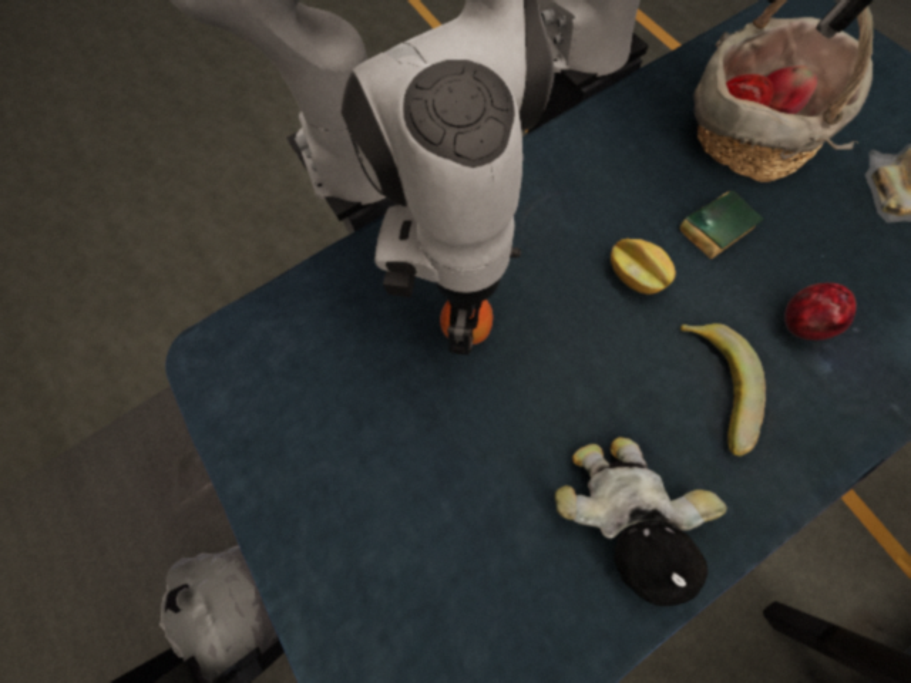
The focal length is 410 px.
Prompt: Which one is more in the foreground, the yellow banana at [748, 407] or the basket at [770, 43]?
Response: the yellow banana

Prompt: Let me know whether the yellow star fruit at [649, 278] exceeds 20 centimetres in width. Return a boolean.
Response: false

